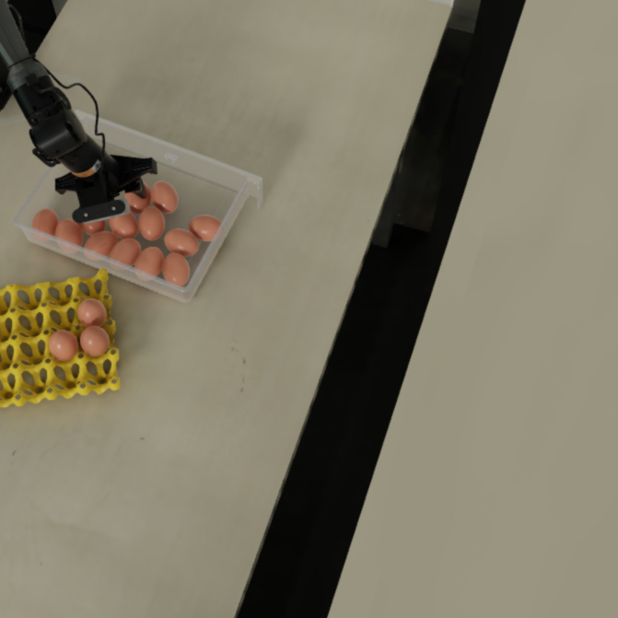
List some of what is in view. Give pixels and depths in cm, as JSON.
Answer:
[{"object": "yellow tray", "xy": [62, 309], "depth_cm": 153.9}]

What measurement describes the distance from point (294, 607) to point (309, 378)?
772 millimetres

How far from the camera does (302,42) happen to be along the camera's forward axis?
1.854 m

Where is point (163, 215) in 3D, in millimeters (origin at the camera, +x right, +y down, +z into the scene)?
(-237, -152, 1627)

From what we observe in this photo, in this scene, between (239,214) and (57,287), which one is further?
(239,214)

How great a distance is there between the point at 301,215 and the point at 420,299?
849mm

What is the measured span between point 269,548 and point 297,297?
77.8 centimetres

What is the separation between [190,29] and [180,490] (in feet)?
2.936

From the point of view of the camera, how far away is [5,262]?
161.9cm

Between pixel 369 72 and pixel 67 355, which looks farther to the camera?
pixel 369 72

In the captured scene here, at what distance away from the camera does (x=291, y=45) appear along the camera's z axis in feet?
6.073

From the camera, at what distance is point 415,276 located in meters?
2.490

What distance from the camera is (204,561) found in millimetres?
1386

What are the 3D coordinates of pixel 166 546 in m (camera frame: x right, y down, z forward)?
(-0.201, 0.334, 1.396)

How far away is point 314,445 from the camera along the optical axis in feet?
7.445

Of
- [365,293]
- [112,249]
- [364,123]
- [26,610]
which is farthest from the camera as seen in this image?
[365,293]

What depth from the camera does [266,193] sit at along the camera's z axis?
5.547 ft

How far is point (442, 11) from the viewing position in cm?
189.5
